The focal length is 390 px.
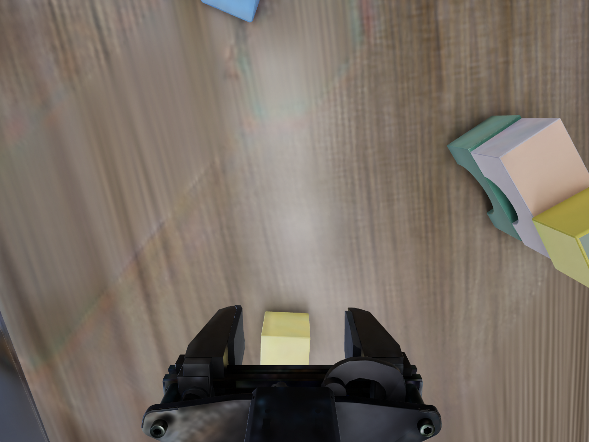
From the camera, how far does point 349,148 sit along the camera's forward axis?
23.0 centimetres

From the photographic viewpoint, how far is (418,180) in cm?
23.4

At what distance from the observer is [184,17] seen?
21.3 centimetres

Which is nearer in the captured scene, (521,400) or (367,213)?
(367,213)

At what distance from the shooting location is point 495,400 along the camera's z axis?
273mm

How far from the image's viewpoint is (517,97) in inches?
8.74

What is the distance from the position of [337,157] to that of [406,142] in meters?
0.04

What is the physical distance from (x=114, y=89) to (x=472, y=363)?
286mm

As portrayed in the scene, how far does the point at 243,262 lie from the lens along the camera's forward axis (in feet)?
0.81

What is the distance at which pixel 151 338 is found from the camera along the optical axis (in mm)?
262

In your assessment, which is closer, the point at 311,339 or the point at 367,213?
the point at 367,213

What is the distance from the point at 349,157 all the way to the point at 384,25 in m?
0.07

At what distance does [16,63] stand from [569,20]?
307mm

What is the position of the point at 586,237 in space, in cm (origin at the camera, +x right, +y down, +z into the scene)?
(11.2, 0.6, 14.9)

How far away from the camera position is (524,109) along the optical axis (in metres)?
0.22

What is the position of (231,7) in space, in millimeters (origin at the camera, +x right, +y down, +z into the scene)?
(-33, -114, 208)

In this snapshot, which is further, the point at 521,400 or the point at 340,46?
the point at 521,400
